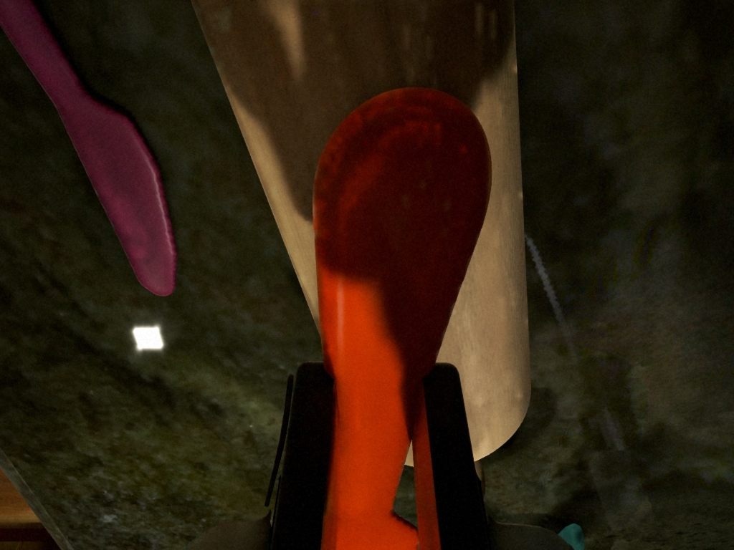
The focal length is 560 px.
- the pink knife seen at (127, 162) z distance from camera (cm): 17.3
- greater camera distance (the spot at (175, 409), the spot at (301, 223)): spot at (175, 409)
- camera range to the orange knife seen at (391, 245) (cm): 7.1
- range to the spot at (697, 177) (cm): 18.3
